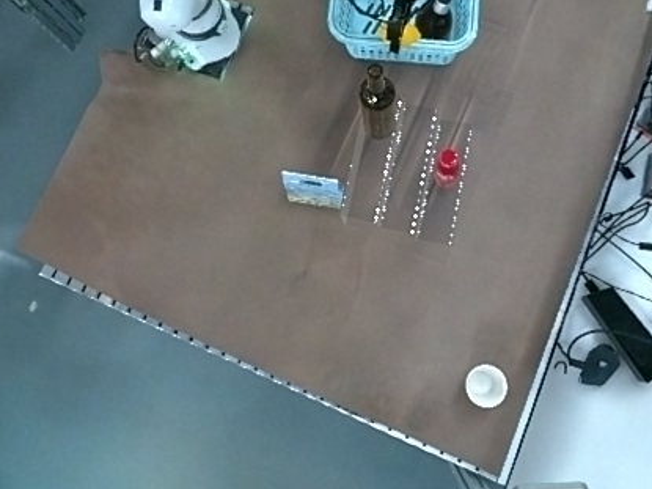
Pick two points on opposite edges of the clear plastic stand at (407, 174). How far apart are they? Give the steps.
Actual size: about 28.3 cm
Endpoints: (396, 231), (421, 107)
Size in the image = sqrt((421 - 396)^2 + (231 - 107)^2) = 126 px
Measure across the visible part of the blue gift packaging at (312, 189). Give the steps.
Actual size: about 12.9 cm
Endpoints: (284, 185), (342, 195)
Size in the image = sqrt((342 - 284)^2 + (195 - 185)^2) = 59 px
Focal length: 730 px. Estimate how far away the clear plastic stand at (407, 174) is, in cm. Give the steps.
Depth = focal length * actual size / size in the image = 730 * 28.3 / 126 = 164.0 cm
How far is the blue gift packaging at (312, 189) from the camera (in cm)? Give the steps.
Depth = focal length * actual size / size in the image = 730 * 12.9 / 59 = 159.6 cm
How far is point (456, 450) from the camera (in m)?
1.55
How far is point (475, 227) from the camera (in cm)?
165.4
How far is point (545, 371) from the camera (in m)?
1.57
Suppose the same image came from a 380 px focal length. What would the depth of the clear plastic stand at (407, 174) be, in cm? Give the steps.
Depth = focal length * actual size / size in the image = 380 * 28.3 / 126 = 85.3 cm
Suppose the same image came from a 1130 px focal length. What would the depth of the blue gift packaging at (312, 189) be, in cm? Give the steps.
Depth = focal length * actual size / size in the image = 1130 * 12.9 / 59 = 247.1 cm
